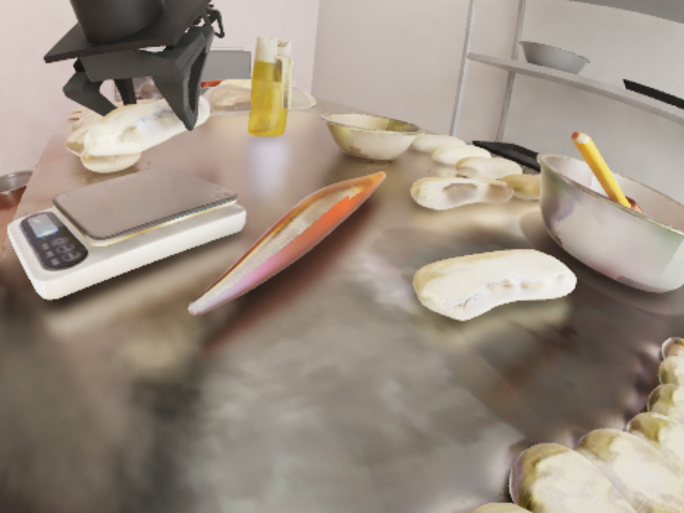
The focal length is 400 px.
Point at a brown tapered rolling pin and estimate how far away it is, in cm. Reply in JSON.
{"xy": [285, 248], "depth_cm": 25.3}
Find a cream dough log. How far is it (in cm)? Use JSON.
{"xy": [138, 137], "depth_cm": 21.8}
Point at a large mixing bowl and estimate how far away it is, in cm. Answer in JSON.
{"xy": [628, 242], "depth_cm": 27.0}
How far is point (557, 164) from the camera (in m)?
0.417
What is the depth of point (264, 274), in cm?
23.9
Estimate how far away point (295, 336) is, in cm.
21.5
